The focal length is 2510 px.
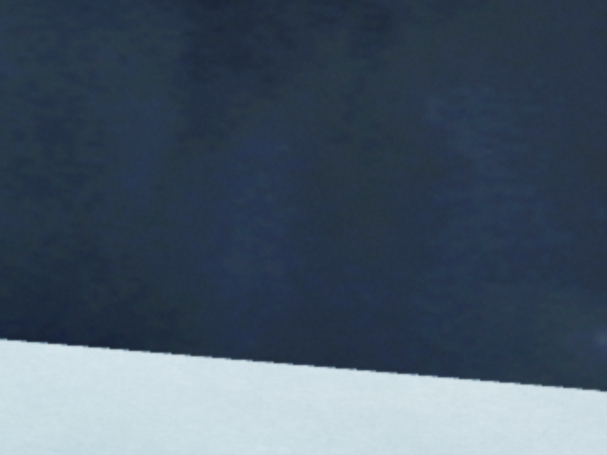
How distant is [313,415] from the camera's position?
70.5cm

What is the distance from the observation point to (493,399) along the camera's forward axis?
72.9 cm

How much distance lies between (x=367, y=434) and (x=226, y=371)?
6.5 cm

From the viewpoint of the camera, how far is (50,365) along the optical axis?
736 millimetres

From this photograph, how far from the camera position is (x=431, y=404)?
0.721 meters

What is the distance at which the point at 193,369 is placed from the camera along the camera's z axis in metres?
0.741

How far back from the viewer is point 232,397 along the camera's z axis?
2.351 ft

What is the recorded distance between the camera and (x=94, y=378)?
2.384ft

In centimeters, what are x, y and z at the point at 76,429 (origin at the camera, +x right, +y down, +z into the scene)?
(-6.2, 5.5, 68.2)

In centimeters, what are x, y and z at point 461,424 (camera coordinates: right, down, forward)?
(4.4, 5.5, 70.5)

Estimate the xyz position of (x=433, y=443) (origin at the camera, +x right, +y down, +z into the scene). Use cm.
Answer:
(3.6, 5.9, 68.7)

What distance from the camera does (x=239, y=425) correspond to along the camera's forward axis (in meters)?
0.692

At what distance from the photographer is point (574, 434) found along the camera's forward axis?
0.702m
